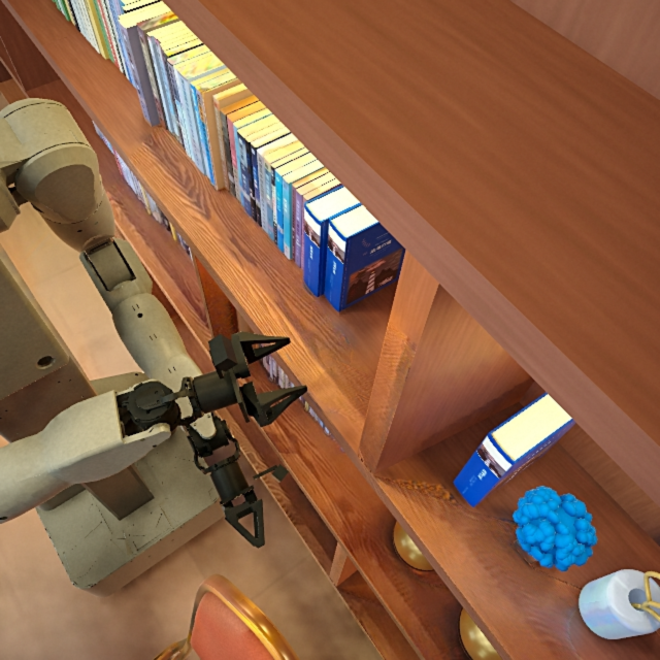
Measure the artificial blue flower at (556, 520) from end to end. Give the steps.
Actual size ~ 9.8 cm
Edges: (543, 565), (565, 494)
Size in the image = sqrt((565 - 543)**2 + (565 - 494)**2) = 74 px
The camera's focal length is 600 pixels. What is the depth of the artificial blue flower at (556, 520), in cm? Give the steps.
Distance from the camera = focal length * actual size / size in the image = 600 * 9.8 / 74 = 79.5 cm
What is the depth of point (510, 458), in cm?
76.4
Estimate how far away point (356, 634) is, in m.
1.923
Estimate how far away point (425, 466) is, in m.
0.971
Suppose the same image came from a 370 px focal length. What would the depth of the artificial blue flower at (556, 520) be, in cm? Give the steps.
Distance from the camera = focal length * actual size / size in the image = 370 * 9.8 / 74 = 49.0 cm
